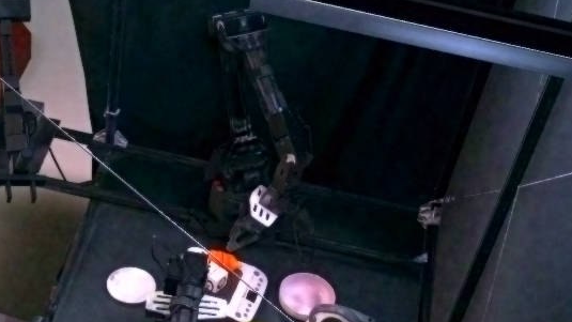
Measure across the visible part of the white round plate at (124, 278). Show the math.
True size ≈ 10.0 cm
Edges: (106, 285), (155, 285)
Size in the image = 155 - 106 = 49 px
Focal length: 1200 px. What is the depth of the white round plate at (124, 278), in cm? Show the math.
Distance = focal length · true size / size in the image = 1200 · 10.0 / 49 = 244.9 cm
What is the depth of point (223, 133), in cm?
269.9
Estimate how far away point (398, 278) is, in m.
2.58
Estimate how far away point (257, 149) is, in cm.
250.8
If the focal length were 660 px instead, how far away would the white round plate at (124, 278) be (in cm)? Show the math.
Distance = focal length · true size / size in the image = 660 · 10.0 / 49 = 134.7 cm
